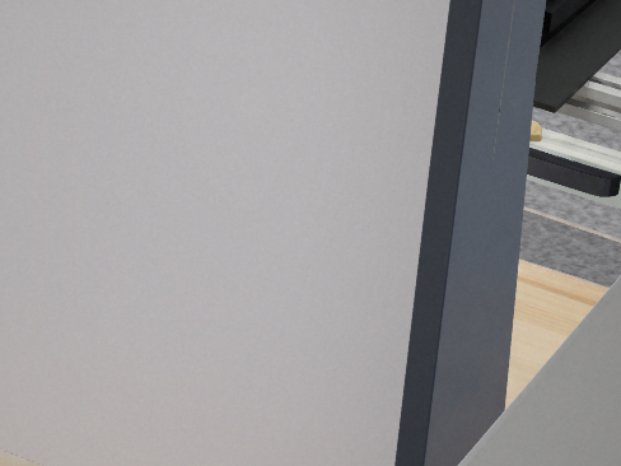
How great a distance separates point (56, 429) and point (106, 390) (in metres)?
0.034

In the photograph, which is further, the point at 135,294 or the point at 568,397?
the point at 135,294

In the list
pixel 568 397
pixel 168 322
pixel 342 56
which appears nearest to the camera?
pixel 568 397

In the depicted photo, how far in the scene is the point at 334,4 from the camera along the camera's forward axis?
2.996 feet

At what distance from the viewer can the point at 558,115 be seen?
267.5 cm

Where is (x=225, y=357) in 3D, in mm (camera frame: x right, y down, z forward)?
(-31, 46, 1001)

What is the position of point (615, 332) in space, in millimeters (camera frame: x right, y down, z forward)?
(84, 27, 744)

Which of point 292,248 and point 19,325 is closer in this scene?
point 292,248

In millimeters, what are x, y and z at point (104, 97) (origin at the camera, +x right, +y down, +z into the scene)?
(-74, -49, 975)

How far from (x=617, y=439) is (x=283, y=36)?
0.274m

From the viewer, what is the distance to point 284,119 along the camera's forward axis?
0.943 meters

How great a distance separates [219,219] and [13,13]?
0.346ft

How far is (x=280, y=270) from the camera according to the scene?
97.2 cm

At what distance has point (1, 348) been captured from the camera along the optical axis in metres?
1.051

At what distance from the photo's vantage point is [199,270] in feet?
3.245

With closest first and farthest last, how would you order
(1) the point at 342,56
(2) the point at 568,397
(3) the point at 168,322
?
(2) the point at 568,397 → (1) the point at 342,56 → (3) the point at 168,322

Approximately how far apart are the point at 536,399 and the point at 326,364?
274 millimetres

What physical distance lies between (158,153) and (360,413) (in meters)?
0.119

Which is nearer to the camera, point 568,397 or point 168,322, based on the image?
point 568,397

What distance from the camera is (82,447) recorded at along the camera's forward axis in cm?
105.4

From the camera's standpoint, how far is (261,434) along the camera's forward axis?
1008 mm

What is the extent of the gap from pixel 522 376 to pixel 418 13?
29.3cm

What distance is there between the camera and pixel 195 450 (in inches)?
40.43
